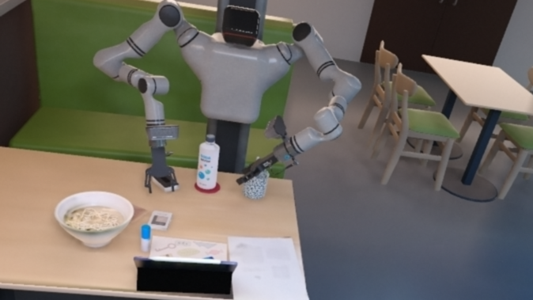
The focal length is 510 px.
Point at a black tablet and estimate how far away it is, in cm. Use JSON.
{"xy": [174, 279], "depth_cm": 134.7}
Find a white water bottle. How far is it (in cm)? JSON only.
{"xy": [204, 168], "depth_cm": 175.9}
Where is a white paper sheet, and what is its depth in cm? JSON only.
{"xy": [279, 280], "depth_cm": 147.7}
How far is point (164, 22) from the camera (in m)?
1.627
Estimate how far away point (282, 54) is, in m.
1.724
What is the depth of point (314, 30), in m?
1.696
